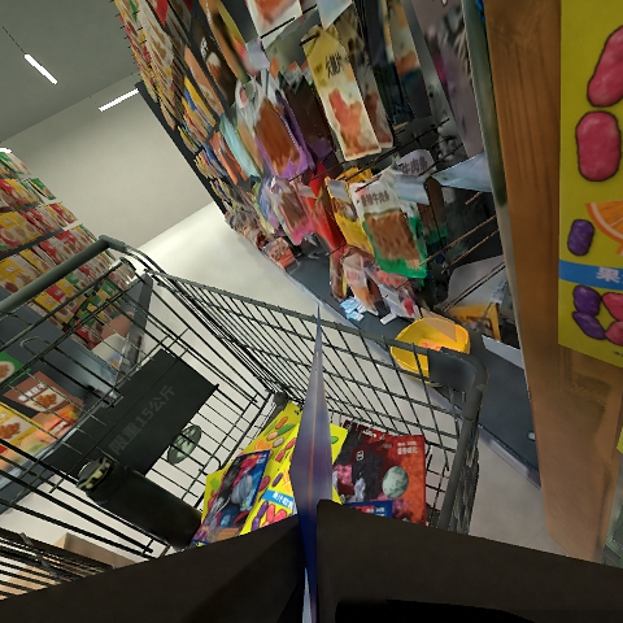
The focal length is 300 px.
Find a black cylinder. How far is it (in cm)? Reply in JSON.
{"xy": [178, 526], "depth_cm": 55.4}
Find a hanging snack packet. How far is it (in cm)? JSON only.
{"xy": [336, 97], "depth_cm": 66.9}
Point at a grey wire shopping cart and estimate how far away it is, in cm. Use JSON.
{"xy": [179, 388], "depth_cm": 65.9}
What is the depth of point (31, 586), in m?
0.819
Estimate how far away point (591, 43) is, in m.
0.132
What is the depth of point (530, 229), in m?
0.233
